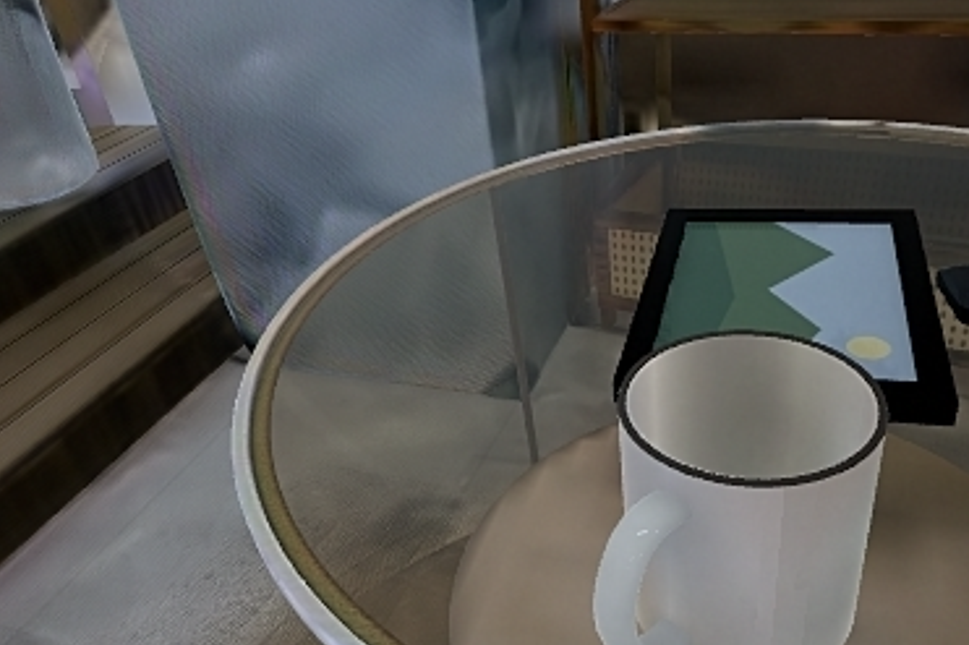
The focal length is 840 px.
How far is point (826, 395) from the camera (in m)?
0.278
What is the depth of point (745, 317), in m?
0.450
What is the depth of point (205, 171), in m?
1.162
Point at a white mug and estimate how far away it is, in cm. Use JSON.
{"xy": [771, 458], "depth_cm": 31.0}
